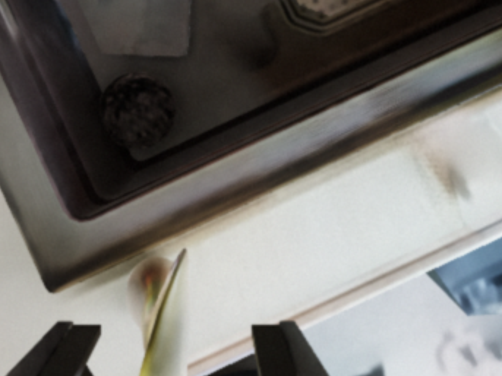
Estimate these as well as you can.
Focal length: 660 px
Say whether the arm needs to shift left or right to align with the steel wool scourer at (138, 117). left
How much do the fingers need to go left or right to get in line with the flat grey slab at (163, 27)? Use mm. 32 to the left
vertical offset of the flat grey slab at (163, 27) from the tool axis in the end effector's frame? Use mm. 140 up
